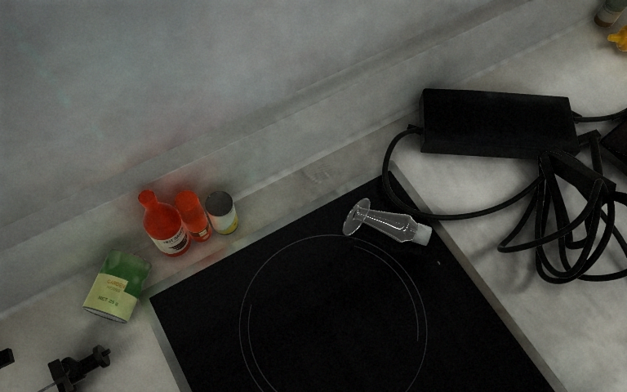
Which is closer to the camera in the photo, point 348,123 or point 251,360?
point 251,360

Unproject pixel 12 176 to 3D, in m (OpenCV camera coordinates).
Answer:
(-0.221, -0.014, 0.365)

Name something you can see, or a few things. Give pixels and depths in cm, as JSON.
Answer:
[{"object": "herb can", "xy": [109, 300], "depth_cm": 43.9}, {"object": "little clear bottle", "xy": [395, 222], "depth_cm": 49.0}, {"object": "red bottle", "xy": [165, 238], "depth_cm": 45.2}, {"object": "black power adapter", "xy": [515, 130], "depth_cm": 54.8}, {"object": "small spice jar", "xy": [225, 214], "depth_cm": 46.9}]

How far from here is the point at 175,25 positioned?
1.090ft

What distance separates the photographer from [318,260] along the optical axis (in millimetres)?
499

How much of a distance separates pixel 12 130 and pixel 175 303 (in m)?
0.218

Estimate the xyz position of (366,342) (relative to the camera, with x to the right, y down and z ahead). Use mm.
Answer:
(50, 137, 465)

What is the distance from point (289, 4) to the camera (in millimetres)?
373

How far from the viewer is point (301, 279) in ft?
1.607

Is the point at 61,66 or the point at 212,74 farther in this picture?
the point at 212,74

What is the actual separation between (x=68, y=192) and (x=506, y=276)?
0.417m

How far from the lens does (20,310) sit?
0.474 meters

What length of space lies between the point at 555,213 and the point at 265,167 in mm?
306

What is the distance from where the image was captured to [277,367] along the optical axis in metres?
0.453

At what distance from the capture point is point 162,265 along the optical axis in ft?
1.630

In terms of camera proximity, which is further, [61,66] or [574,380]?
[574,380]

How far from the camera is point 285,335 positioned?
1.530 feet

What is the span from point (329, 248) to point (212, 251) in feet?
0.389
